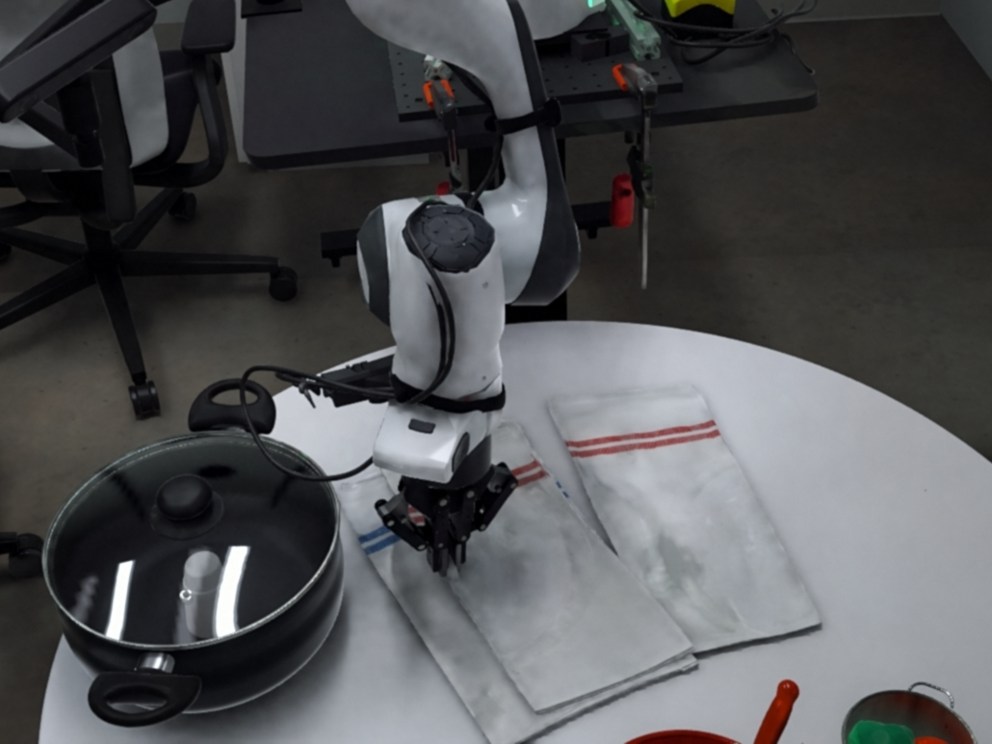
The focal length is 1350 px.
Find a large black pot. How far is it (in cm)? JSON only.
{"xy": [251, 658], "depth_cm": 105.8}
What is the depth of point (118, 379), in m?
2.574
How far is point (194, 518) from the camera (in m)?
1.095
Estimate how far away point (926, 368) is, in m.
2.475
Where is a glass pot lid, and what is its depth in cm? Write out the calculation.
Pixel: (114, 545)
Edge pixels: (47, 588), (334, 492)
Size in pixels = √((334 − 47)² + (588 − 492)²) = 303 px
Physical size ≈ 24.4 cm
Depth = focal length × physical size ÷ size in pixels = 1350 × 24.4 ÷ 303 = 108.7 cm
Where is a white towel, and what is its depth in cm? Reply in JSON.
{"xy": [655, 480], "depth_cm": 128.6}
